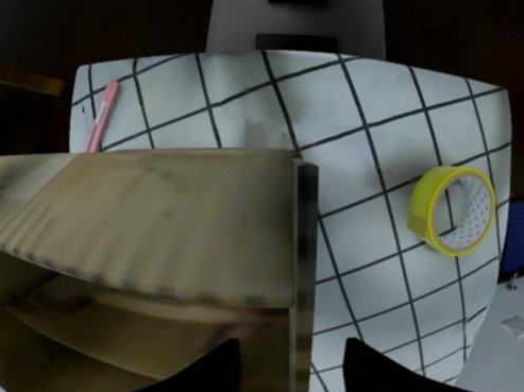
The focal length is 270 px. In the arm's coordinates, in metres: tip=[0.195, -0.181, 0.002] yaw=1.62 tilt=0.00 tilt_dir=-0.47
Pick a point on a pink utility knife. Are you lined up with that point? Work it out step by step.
Pink utility knife: at (108, 98)
Spot straight below the gripper: (292, 324)
Error right in the picture: about -0.213 m
Error up in the picture: about 0.130 m
Picture right, in the arm's axes = (cos(yaw), sin(yaw)) = (cos(1.62), sin(1.62)) = (-0.049, 0.999)
Picture up, in the arm's axes = (-sin(yaw), cos(yaw)) = (-0.999, -0.049)
Move = error right * picture right + error up * picture up = -0.213 * (-0.049, 0.999) + 0.130 * (-0.999, -0.049) = (-0.119, -0.219) m
Target = tip + move = (0.195, -0.181) + (-0.119, -0.219) = (0.076, -0.400) m
Length of the move = sqrt((-0.119)^2 + (-0.219)^2) = 0.249 m
Lined up (within 0.02 m)? 0.249 >= 0.02, so no
